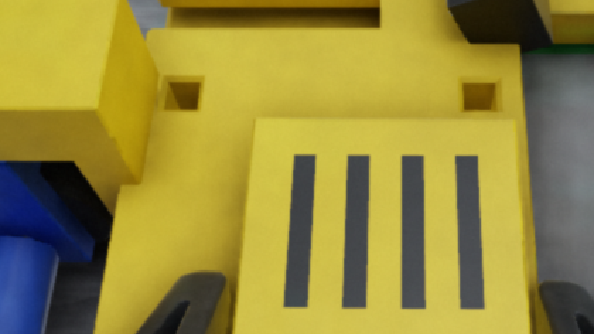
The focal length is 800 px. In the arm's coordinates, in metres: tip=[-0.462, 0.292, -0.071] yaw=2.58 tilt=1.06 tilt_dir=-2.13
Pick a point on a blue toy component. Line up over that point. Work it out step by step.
Blue toy component: pixel (16, 313)
Spot straight below the gripper: (391, 289)
Error right in the picture ~ -0.053 m
Error up in the picture ~ 0.001 m
Picture right, in the arm's axes = (cos(yaw), sin(yaw)) = (cos(2.58), sin(2.58)) = (-0.846, 0.533)
Picture up, in the arm's axes = (-sin(yaw), cos(yaw)) = (-0.533, -0.846)
Move = error right * picture right + error up * picture up = -0.053 * (-0.846, 0.533) + 0.001 * (-0.533, -0.846) = (0.044, -0.029) m
New position = tip + move = (-0.462, 0.292) + (0.044, -0.029) = (-0.418, 0.263) m
Length of the move = sqrt(0.044**2 + (-0.029)**2) = 0.053 m
Lined up to begin with (within 0.02 m)? 0.053 >= 0.02, so no
